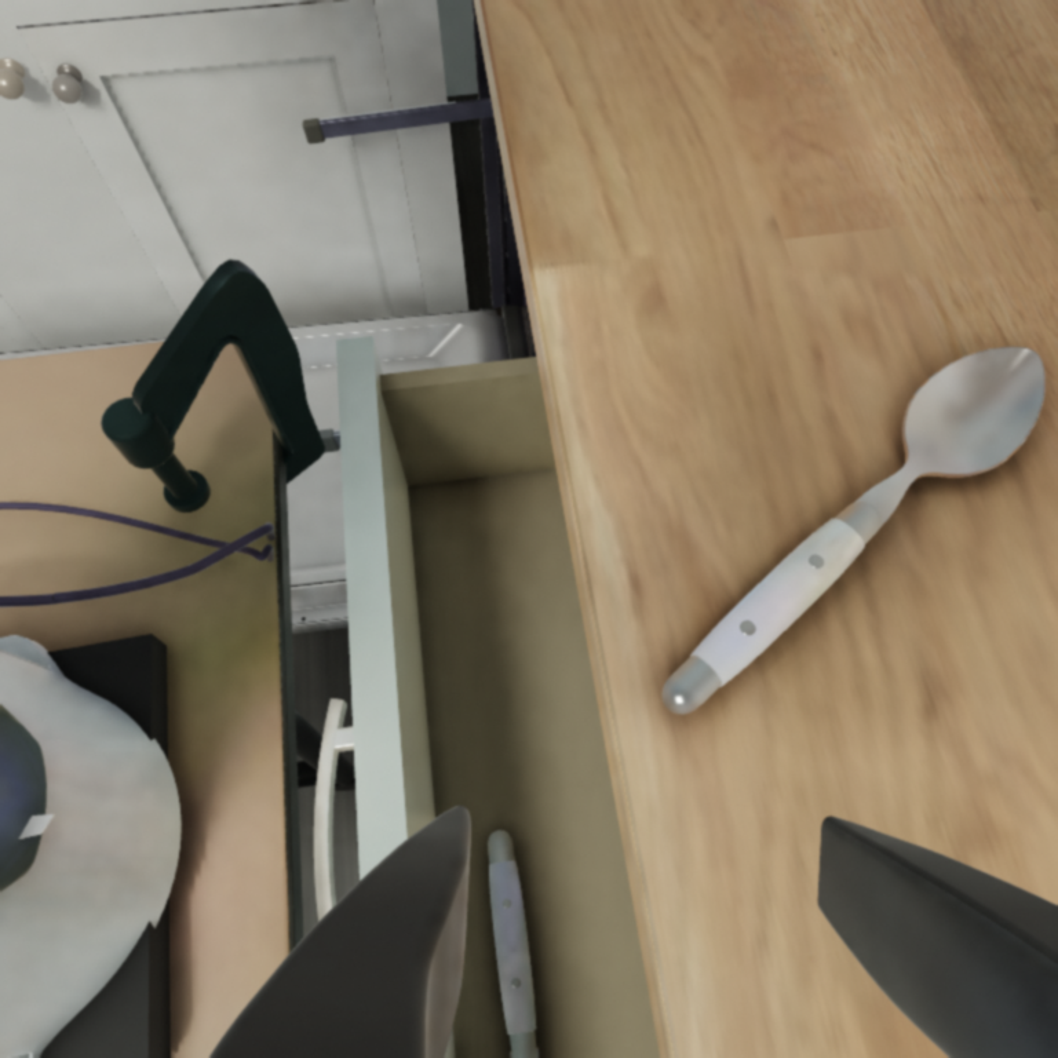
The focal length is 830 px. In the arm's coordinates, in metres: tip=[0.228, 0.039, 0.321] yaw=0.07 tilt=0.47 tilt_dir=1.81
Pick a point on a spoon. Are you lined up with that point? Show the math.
Spoon: at (971, 409)
Going straight down, the gripper lands at: (574, 910)
Offset right in the picture ≈ 0.125 m
Offset up in the picture ≈ 0.149 m
Picture right, in the arm's axes = (cos(yaw), sin(yaw)) = (cos(0.07), sin(0.07)) = (0.998, 0.070)
Picture up, in the arm's axes = (-sin(yaw), cos(yaw)) = (-0.070, 0.998)
Move = offset right × picture right + offset up × picture up = 0.125 × (0.998, 0.070) + 0.149 × (-0.070, 0.998) = (0.114, 0.157) m
New position = tip + move = (0.228, 0.039) + (0.114, 0.157) = (0.342, 0.196) m
Length of the move = √(0.114² + 0.157²) = 0.194 m
Lined up (within 0.02 m)? 0.194 ≥ 0.02, so no
